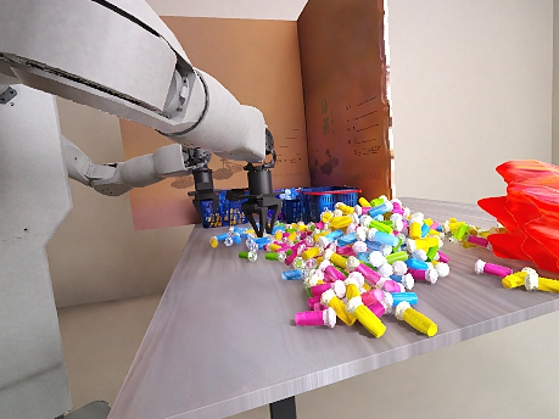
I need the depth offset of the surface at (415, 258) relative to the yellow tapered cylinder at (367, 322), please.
From the viewpoint, the surface at (415, 258) is farther than the yellow tapered cylinder at (367, 322) by approximately 16.8 centimetres.
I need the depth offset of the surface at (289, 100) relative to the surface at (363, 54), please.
From the viewpoint, the surface at (289, 100) is farther than the surface at (363, 54) by approximately 56.8 centimetres.
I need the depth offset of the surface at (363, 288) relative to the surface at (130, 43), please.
From the viewpoint, the surface at (363, 288) is farther than the surface at (130, 43) by approximately 23.8 centimetres.
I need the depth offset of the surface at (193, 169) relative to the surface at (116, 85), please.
From the viewpoint, the surface at (193, 169) is farther than the surface at (116, 85) by approximately 70.7 centimetres.
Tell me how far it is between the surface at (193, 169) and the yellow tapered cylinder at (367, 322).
In the real scene, the surface at (193, 169) and the yellow tapered cylinder at (367, 322) are separated by 73.7 centimetres, point to point.
